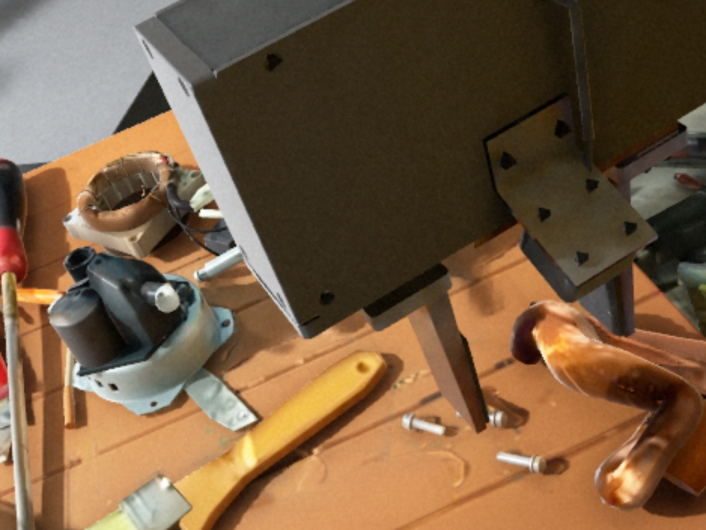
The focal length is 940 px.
* **distance from camera to the copper wound stator near column 122, row 194:** 59.5 cm.
* **closer: the motor housing near column 115, row 327 or point column 536, row 428:** Point column 536, row 428.
* **point column 681, row 106 camera depth:** 27.7 cm.
* **point column 107, row 405 vs point column 511, row 71 nearer camera:** Point column 511, row 71.
* **point column 477, row 110 range from camera:** 24.1 cm.
